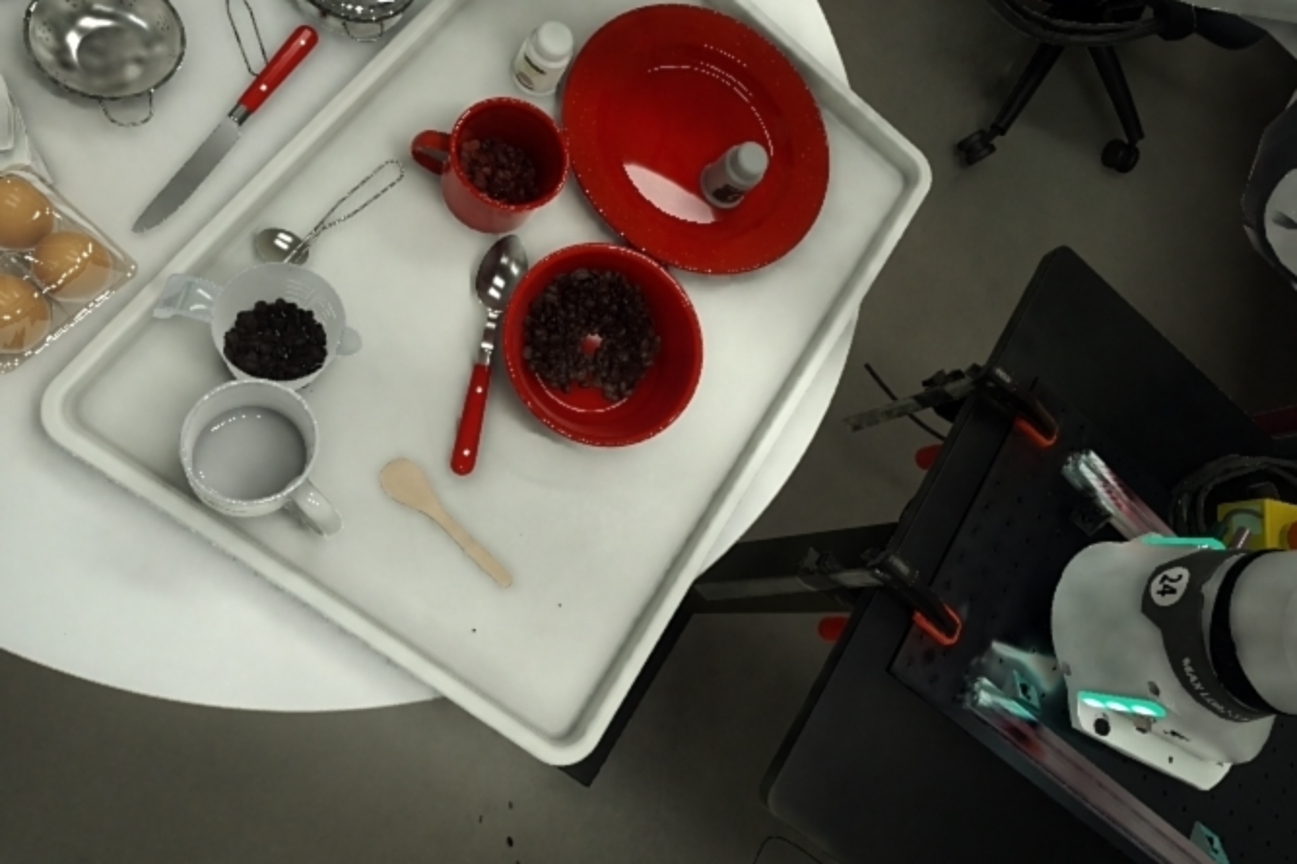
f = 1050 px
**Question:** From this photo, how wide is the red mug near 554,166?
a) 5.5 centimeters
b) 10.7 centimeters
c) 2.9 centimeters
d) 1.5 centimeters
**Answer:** b)

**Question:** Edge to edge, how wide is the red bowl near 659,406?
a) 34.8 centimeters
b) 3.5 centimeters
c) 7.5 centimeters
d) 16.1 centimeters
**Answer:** d)

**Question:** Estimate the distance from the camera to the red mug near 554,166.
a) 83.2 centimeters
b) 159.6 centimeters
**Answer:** a)

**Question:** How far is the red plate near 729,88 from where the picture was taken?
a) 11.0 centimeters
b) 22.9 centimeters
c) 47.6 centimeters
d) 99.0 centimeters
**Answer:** d)

